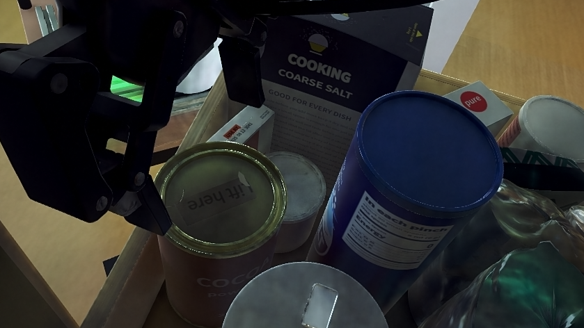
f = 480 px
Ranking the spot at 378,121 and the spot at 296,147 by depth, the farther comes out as the spot at 296,147.
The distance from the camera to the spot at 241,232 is twenty-seven centimetres.
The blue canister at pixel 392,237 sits twenty-three centimetres from the camera.
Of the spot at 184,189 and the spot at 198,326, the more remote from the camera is the spot at 198,326.
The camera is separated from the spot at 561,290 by twenty-three centimetres.
